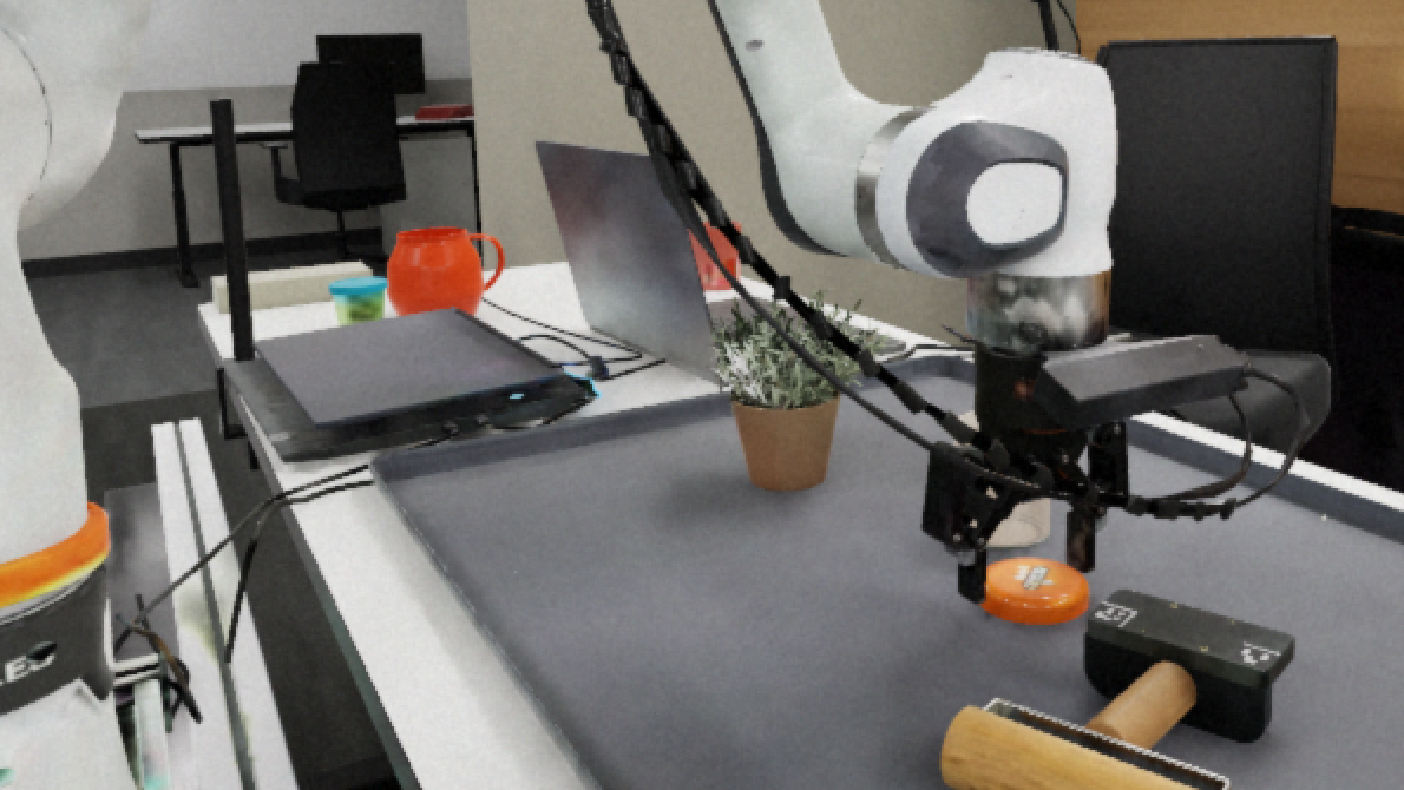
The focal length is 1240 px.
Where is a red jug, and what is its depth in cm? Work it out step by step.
Pixel: (451, 277)
Endpoints: (387, 272), (502, 272)
Size in the image = 502 - 387 = 115 px
True size: about 16.0 cm
Distance = focal length * true size / size in the image = 1240 * 16.0 / 115 = 172.5 cm
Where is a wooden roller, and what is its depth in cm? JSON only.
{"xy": [1041, 774], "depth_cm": 56.5}
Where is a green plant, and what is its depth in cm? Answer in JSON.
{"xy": [775, 446], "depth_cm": 100.6}
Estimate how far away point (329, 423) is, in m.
1.117
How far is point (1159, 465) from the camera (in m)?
1.056
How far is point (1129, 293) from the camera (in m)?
2.323
